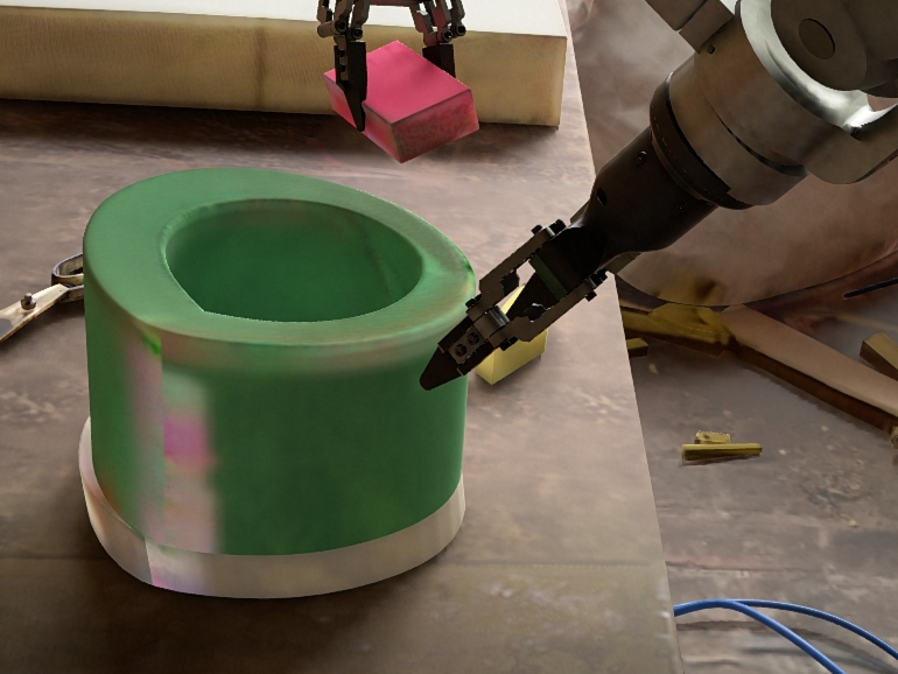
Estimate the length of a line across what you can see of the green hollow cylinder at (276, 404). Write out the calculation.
Actual span ~ 27.2 cm
Edge pixels: (272, 598), (281, 171)
Span in pixels = sqrt((281 - 272)**2 + (598 - 171)**2) = 427 px
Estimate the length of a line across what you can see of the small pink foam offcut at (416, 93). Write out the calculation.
Actual span ~ 6.6 cm
Edge pixels: (366, 116), (453, 78)
Span in pixels = sqrt((453 - 366)**2 + (116 - 78)**2) = 95 px
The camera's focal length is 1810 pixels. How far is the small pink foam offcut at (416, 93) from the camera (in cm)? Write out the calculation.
Depth = focal length * actual span / span in pixels = 1810 * 6.6 / 95 = 125.7 cm
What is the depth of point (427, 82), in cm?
124.3
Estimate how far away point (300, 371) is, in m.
0.989
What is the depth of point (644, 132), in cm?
82.0
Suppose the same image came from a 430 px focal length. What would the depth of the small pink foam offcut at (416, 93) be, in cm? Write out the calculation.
Depth = focal length * actual span / span in pixels = 430 * 6.6 / 95 = 29.9 cm
